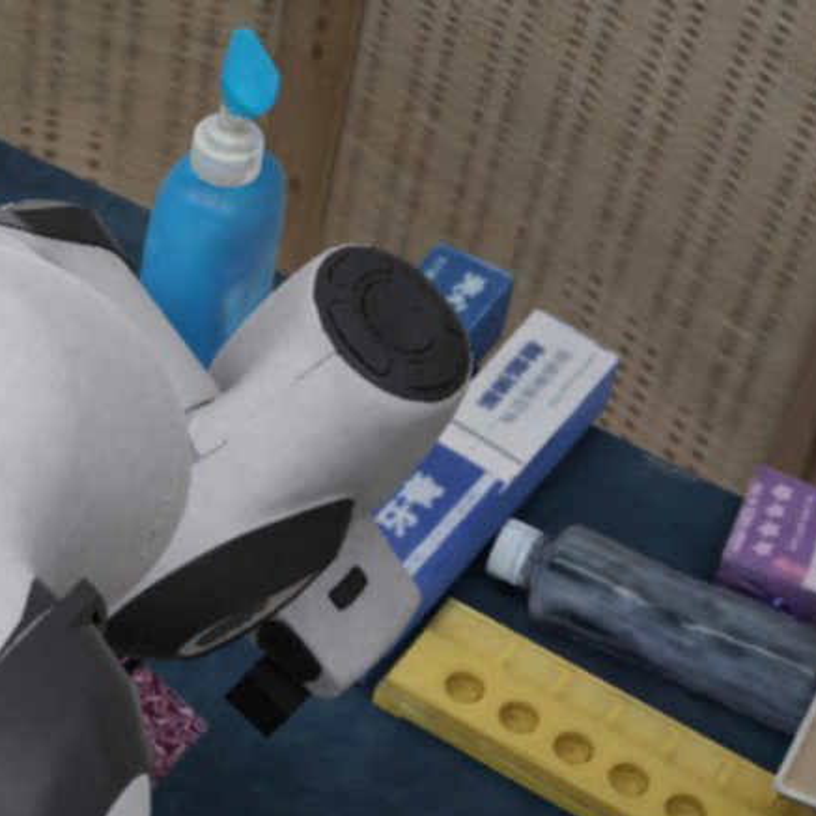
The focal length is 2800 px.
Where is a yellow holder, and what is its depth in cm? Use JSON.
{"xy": [527, 712], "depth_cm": 144.9}
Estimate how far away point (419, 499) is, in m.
1.499
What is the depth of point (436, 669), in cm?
145.4
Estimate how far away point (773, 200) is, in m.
1.973
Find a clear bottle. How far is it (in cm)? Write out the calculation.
Pixel: (712, 637)
Endpoints: (653, 670), (693, 578)
Span in pixels = √((693 - 653)² + (670 - 578)²) = 100 px
Real span ≈ 5.2 cm
Distance = focal length · real span / span in pixels = 2800 · 5.2 / 100 = 145.6 cm
